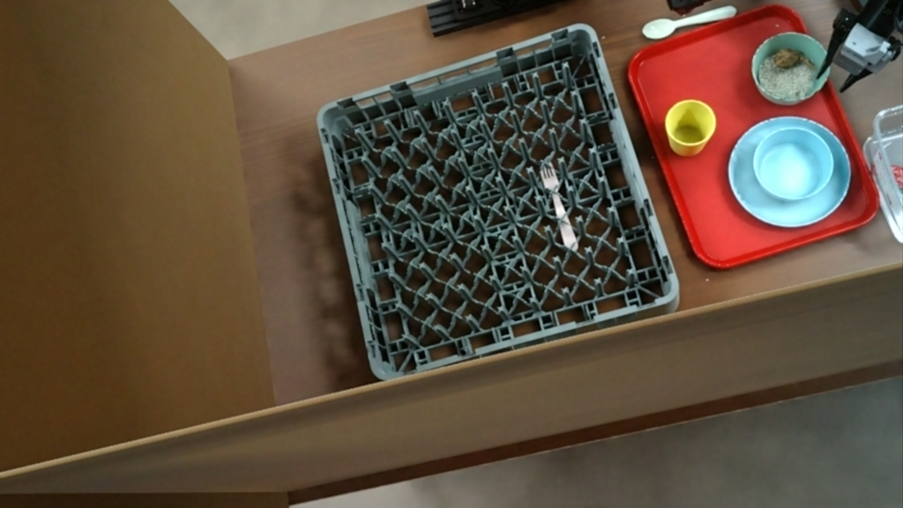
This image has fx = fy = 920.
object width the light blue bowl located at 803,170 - 12 centimetres
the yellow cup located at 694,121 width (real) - 8 centimetres
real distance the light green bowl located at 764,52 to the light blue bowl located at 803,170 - 21 centimetres
